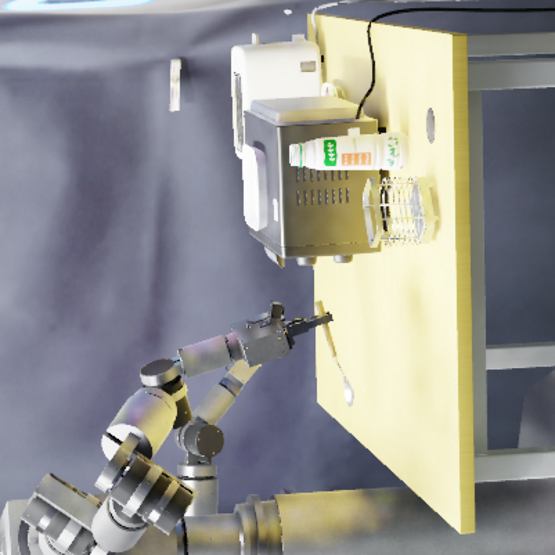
the white square tray at (251,208)–the white drink bottle at (393,148) distance ... 0.45 m.
the surface at (198,345)–the silver wire basket at (421,197) distance ... 0.44 m.
the surface at (267,265)–the surface at (143,321) distance ... 0.30 m.
the surface at (443,343)–the surface at (223,420) distance ... 1.67 m.
